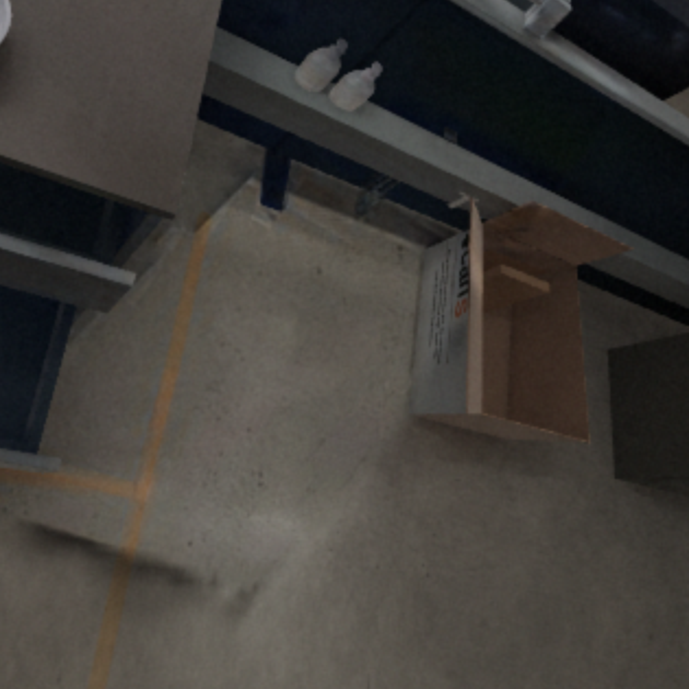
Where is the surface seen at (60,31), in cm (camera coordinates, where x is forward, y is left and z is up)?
(69.9, 33.5, 37.8)

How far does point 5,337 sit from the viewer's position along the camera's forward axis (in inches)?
41.52

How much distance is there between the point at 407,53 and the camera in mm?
1345

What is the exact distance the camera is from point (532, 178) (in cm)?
177.1

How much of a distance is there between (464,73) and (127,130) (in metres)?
0.920

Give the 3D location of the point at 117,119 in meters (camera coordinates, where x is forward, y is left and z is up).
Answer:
(0.720, 0.271, 0.278)

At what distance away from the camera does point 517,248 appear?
1.959 m

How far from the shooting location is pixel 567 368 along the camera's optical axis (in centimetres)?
195.7

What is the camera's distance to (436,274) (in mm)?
2010

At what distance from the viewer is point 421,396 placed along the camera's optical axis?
6.261 ft

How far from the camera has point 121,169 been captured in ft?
2.336
